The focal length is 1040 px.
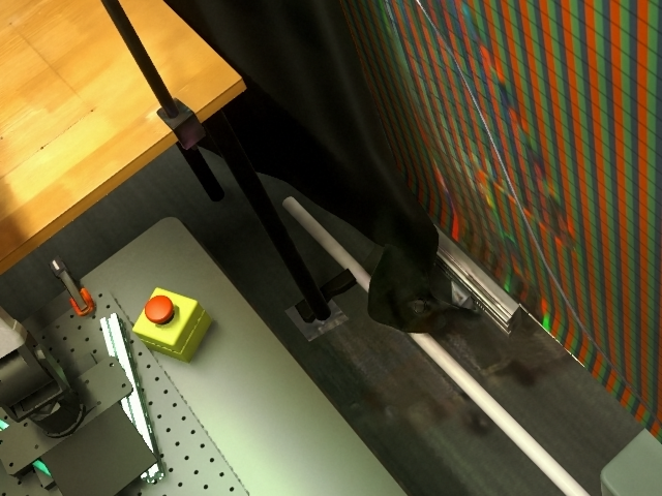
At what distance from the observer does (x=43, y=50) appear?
1.831m

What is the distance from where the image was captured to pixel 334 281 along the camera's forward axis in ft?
7.924

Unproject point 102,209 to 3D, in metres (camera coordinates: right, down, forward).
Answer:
(-0.602, -0.102, 2.745)

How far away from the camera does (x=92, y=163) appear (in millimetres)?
1667

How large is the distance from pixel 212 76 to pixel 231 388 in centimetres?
55.1

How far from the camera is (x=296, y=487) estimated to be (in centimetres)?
132.2

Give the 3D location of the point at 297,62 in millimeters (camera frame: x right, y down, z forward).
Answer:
(-62, -341, 1911)

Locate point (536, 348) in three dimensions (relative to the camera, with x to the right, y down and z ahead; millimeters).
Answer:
(444, 218, 2247)

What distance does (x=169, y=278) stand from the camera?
1534mm

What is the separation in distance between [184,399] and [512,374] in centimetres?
100.1

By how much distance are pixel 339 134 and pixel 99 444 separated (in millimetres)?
894

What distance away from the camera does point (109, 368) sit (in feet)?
4.690

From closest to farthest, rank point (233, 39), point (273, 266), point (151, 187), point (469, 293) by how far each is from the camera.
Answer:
point (233, 39) → point (469, 293) → point (273, 266) → point (151, 187)

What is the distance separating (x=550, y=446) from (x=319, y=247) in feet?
2.424

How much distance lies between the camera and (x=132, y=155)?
1655 millimetres

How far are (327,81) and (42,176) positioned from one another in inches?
21.30

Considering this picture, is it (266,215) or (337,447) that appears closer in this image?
(337,447)

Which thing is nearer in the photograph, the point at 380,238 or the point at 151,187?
the point at 380,238

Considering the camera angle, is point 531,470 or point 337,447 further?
point 531,470

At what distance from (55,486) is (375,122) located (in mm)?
866

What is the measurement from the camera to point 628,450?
1960mm

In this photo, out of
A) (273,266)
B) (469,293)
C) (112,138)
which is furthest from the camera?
(273,266)

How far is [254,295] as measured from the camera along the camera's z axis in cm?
249.3
